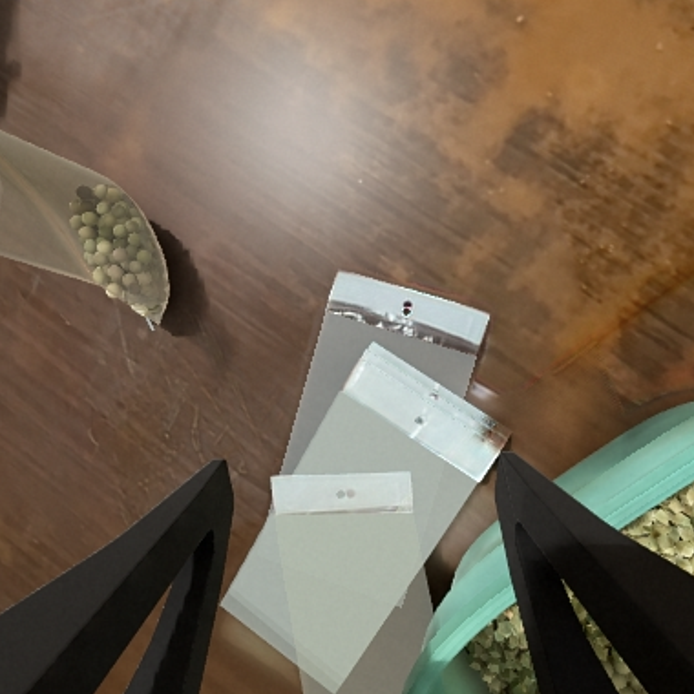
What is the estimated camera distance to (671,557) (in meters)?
0.211

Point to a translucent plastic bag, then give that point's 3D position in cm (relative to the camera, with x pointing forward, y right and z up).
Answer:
[333, 581], at (27.8, -0.7, -13.4)

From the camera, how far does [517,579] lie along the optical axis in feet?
0.319

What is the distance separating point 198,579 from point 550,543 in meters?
0.066

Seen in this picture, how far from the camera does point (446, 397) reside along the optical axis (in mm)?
266

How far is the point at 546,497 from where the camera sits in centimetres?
8.3

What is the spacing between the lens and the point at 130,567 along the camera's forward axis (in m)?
0.069

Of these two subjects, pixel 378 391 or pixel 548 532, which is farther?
pixel 378 391

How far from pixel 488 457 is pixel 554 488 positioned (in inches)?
7.17

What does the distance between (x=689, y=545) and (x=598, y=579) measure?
192 mm

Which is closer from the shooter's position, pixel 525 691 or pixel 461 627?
pixel 461 627

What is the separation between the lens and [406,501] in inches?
10.56

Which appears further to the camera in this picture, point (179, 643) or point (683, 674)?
point (179, 643)

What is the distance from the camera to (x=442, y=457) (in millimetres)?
264

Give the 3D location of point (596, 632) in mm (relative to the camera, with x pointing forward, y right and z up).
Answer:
(231, 121, -138)

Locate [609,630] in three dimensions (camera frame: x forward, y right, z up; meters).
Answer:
(0.063, 0.035, -0.038)

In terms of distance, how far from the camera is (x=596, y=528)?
0.073 metres

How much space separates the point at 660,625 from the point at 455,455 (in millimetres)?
214
